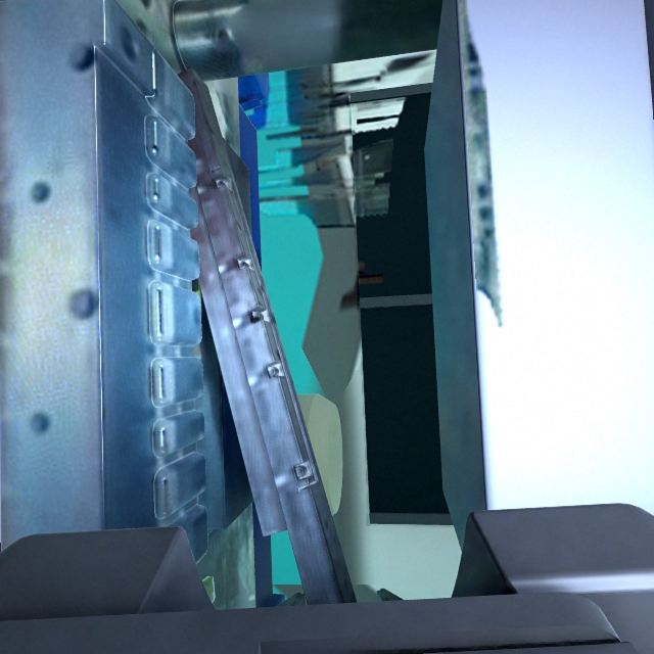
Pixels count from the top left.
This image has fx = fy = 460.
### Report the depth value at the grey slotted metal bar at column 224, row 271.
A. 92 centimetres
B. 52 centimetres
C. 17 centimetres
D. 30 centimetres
C. 17 centimetres

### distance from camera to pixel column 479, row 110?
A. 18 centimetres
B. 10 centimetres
B. 10 centimetres

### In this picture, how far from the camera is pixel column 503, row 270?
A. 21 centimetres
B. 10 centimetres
B. 10 centimetres

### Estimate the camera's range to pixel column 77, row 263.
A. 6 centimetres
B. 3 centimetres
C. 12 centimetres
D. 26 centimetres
C. 12 centimetres

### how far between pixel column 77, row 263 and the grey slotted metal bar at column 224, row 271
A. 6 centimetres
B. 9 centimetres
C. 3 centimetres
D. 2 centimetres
A. 6 centimetres

